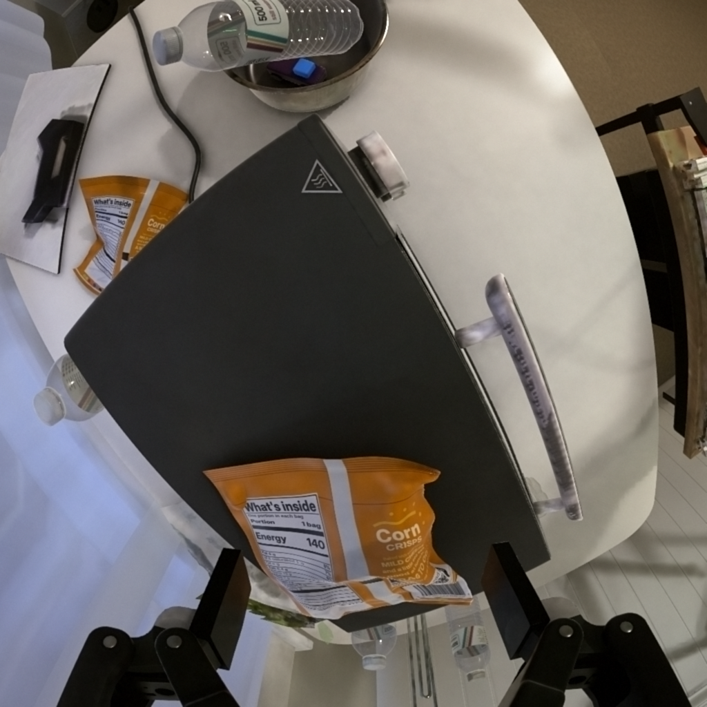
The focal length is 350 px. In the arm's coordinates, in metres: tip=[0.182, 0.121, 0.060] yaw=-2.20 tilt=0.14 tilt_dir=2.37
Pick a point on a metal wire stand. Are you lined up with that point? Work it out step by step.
Metal wire stand: at (427, 659)
Where the gripper would land: (366, 481)
Error right in the image ~ 0.094 m
Error up in the image ~ -0.406 m
Image right, in the arm's axes = (cos(yaw), sin(yaw)) = (cos(-2.20), sin(-2.20)) = (-0.589, -0.808)
Image up, in the arm's axes = (-sin(yaw), cos(yaw)) = (0.808, -0.589)
Move = error right * image right + error up * image up = 0.094 * (-0.589, -0.808) + (-0.406) * (0.808, -0.589) = (-0.383, 0.163) m
Target = tip + move = (0.182, 0.121) + (-0.383, 0.163) = (-0.201, 0.284) m
Length of the move = sqrt((-0.383)**2 + 0.163**2) = 0.416 m
Lined up (within 0.02 m)? 0.416 >= 0.02, so no
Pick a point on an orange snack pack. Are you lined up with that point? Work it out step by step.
Orange snack pack: at (323, 555)
Where the gripper would land: (366, 481)
Error right in the image ~ -0.023 m
Error up in the image ~ -0.051 m
Image right, in the arm's axes = (cos(yaw), sin(yaw)) = (cos(-2.20), sin(-2.20)) = (-0.589, -0.808)
Image up, in the arm's axes = (-sin(yaw), cos(yaw)) = (0.808, -0.589)
Move = error right * image right + error up * image up = -0.023 * (-0.589, -0.808) + (-0.051) * (0.808, -0.589) = (-0.028, 0.049) m
Target = tip + move = (0.182, 0.121) + (-0.028, 0.049) = (0.154, 0.170) m
Length of the move = sqrt((-0.028)**2 + 0.049**2) = 0.056 m
Lined up (within 0.02 m)? 0.056 >= 0.02, so no
